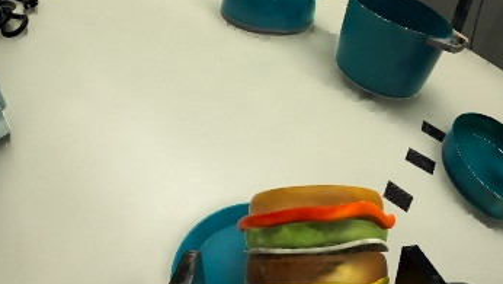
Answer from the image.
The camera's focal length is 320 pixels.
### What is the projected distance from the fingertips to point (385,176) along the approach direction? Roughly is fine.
Point (385,176) lies ahead of the gripper tips, along the gripper axis, by 10 centimeters.

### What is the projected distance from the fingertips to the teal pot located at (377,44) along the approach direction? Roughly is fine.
The teal pot located at (377,44) lies ahead of the gripper tips, along the gripper axis, by 16 centimeters.

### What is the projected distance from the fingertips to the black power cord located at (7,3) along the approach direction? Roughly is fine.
The black power cord located at (7,3) lies ahead of the gripper tips, along the gripper axis, by 17 centimeters.

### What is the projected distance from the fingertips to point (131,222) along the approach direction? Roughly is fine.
Point (131,222) lies ahead of the gripper tips, along the gripper axis, by 5 centimeters.

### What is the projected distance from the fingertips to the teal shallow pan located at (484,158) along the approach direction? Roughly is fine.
The teal shallow pan located at (484,158) lies ahead of the gripper tips, along the gripper axis, by 13 centimeters.

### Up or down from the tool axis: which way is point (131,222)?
To aim directly at point (131,222), the end effector must shift, in its own frame, down.

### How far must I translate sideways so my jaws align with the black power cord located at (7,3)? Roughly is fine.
Lining my fingers up with the black power cord located at (7,3) takes a sideways move of 32 centimeters to the left.

